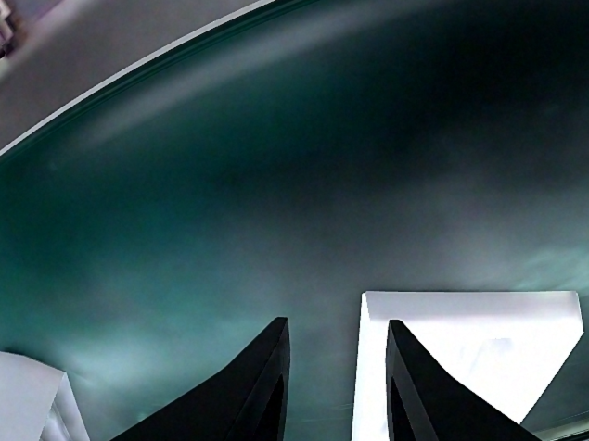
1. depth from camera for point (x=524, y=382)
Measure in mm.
Looks like 187 millimeters.
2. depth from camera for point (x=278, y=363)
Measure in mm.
Looks like 96 millimeters.
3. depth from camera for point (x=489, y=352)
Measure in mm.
Looks like 194 millimeters.
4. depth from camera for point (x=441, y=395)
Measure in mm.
Looks like 68 millimeters.
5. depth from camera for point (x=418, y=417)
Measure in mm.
Looks like 68 millimeters.
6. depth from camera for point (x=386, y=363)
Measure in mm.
Looks like 112 millimeters.
